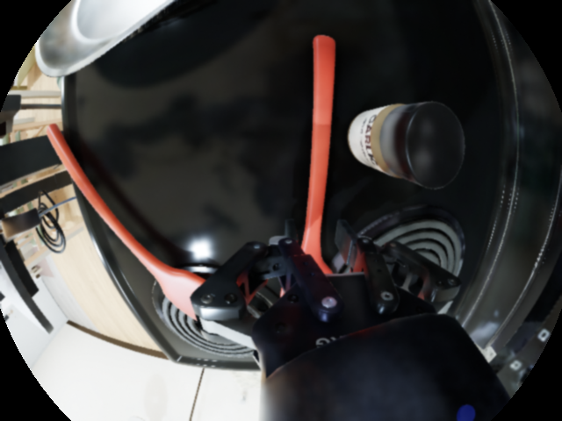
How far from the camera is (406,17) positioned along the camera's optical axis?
0.104 metres

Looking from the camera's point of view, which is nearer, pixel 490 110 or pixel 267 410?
pixel 267 410

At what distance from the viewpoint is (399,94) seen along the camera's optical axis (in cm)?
13.5

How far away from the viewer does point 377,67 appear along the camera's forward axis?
127 mm

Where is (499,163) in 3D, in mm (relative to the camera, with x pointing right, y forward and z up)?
(278, 149, 60)

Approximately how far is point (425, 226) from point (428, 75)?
0.146 meters

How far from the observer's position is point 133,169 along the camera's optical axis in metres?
0.158

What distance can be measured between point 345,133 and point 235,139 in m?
0.087

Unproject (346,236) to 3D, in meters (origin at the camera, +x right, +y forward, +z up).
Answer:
(0.047, 0.142, -0.019)

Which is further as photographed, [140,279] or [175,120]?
[140,279]

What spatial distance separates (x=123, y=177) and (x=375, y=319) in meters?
0.229

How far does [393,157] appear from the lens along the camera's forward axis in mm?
83

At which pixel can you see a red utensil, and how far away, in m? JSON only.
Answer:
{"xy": [176, 279], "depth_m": 0.174}

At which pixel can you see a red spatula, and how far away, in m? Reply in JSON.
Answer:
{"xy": [319, 127], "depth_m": 0.137}

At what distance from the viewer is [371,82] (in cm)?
13.3

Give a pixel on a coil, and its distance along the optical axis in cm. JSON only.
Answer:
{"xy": [450, 263], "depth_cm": 18.3}

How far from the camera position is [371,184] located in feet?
0.537

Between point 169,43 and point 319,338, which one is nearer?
point 319,338

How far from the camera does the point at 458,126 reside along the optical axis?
0.213ft
